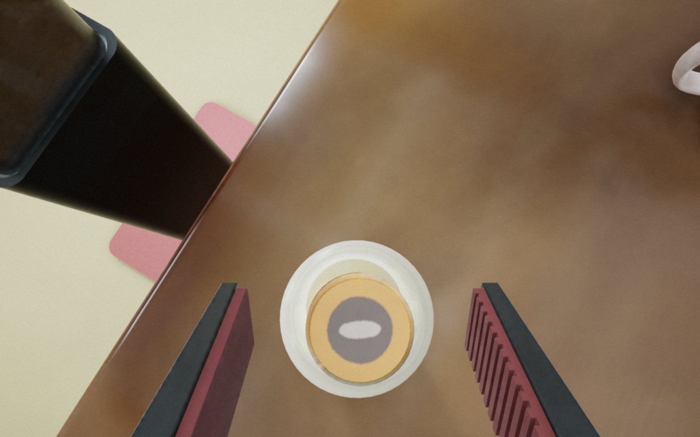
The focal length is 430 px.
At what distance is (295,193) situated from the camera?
1.148 feet

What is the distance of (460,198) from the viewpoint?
1.145 feet

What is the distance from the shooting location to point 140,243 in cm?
107.9

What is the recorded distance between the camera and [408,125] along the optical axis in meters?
0.359

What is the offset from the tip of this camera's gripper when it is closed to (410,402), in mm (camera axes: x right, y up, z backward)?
(43, -111, -192)

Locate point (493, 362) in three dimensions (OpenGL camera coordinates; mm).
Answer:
(35, -35, -105)

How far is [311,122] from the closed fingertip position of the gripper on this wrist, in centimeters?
25.5

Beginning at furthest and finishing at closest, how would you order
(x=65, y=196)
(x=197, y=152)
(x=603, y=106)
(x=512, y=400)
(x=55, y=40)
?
(x=197, y=152), (x=65, y=196), (x=603, y=106), (x=55, y=40), (x=512, y=400)

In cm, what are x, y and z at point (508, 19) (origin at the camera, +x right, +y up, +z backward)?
(13.9, 17.4, -37.5)

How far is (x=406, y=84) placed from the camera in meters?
0.365

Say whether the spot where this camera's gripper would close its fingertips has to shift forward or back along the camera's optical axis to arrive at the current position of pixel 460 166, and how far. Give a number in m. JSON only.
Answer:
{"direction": "forward", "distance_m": 0.222}

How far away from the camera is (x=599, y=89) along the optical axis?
36.4 cm

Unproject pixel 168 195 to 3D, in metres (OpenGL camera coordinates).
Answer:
(-0.240, 0.031, -0.568)

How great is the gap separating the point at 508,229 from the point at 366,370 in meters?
0.256

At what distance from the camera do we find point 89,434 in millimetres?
320

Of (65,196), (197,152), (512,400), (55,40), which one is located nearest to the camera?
(512,400)

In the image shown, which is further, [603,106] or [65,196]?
[65,196]

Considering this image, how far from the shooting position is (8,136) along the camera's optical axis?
323 mm

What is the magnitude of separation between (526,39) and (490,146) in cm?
10.4

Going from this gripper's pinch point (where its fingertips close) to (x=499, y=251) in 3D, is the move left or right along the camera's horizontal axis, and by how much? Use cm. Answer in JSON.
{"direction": "right", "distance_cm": 11.6}

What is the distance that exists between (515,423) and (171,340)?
300 mm

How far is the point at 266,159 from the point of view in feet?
1.163

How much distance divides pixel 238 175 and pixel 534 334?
0.266m

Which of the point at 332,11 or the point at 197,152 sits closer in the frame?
the point at 332,11

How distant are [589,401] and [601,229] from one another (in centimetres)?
13.3

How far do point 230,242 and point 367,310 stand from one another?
240mm

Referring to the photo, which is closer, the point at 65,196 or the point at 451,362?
the point at 451,362
